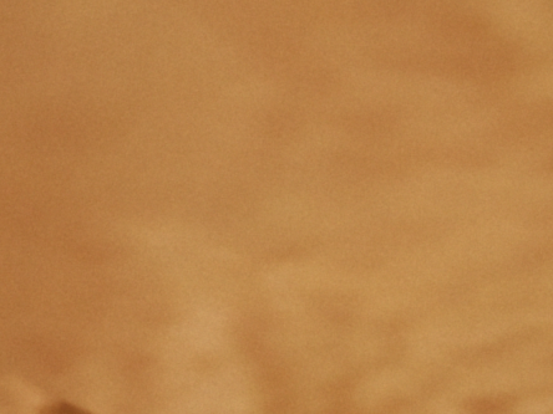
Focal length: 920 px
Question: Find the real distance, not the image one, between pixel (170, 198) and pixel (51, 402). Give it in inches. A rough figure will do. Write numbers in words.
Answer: Three inches

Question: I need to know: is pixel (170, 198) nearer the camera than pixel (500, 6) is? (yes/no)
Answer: No

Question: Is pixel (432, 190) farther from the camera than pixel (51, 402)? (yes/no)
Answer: No

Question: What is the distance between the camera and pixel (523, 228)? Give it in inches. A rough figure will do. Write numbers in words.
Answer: Nine inches

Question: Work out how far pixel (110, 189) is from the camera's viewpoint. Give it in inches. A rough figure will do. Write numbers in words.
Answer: Nine inches

